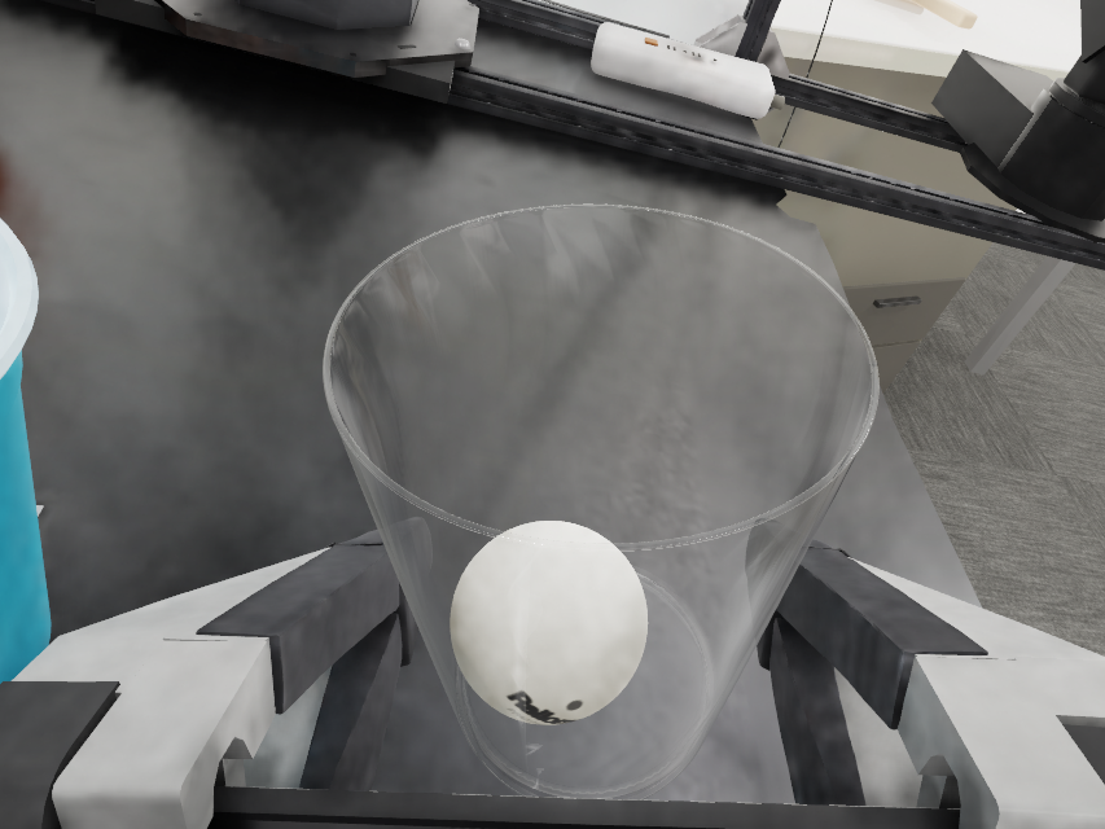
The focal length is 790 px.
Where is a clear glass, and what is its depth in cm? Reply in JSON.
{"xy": [718, 406], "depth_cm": 15.0}
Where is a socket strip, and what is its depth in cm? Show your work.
Pixel: (713, 74)
Edge pixels: (593, 46), (784, 98)
Size in pixels = sqrt((784 - 593)^2 + (98 - 46)^2) = 198 px
Physical size ≈ 15.8 cm
Depth = focal length * physical size / size in pixels = 790 * 15.8 / 198 = 63.0 cm
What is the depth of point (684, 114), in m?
0.592
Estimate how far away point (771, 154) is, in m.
0.525
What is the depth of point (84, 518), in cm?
22.7
